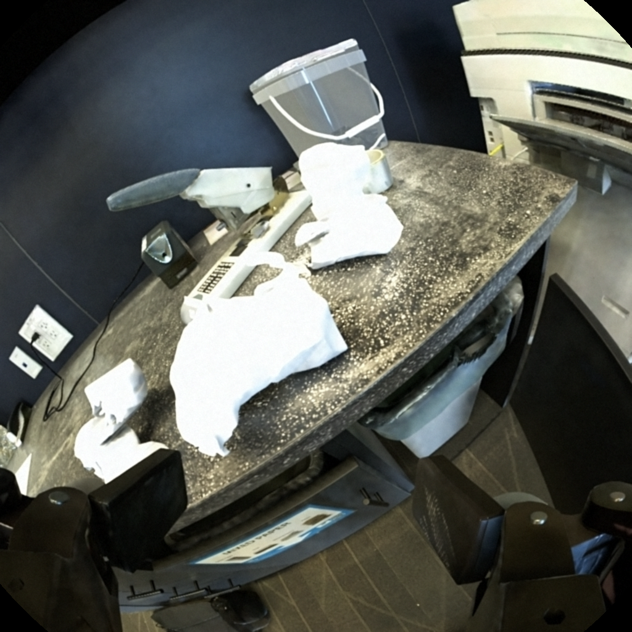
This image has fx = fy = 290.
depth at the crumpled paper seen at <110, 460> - 0.217 m
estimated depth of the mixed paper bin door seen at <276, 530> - 0.374 m
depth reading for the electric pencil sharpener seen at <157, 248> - 0.471 m
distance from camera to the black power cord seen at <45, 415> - 0.478 m
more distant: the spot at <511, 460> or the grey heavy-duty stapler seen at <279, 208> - The spot at <511, 460>
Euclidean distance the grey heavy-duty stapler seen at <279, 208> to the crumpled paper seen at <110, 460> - 0.451 m
